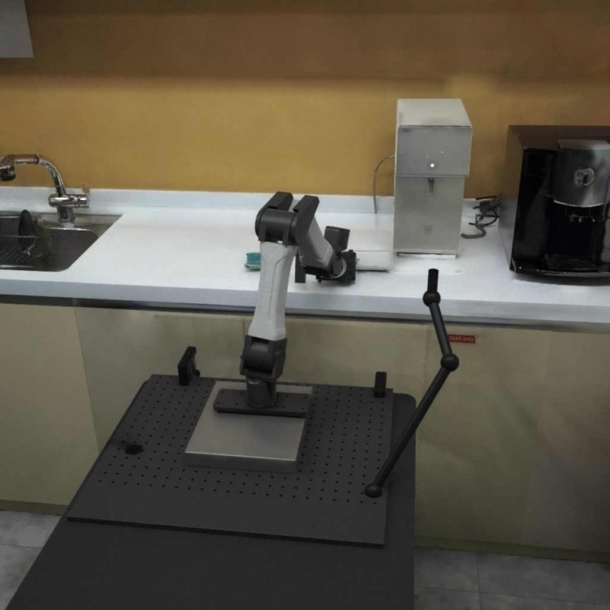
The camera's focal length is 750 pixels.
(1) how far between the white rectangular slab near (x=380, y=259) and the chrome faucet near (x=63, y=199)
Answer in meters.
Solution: Around 1.07 m, point to point.
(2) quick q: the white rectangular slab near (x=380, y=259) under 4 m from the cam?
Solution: yes
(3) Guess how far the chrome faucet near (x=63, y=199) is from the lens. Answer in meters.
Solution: 2.39 m from the camera.
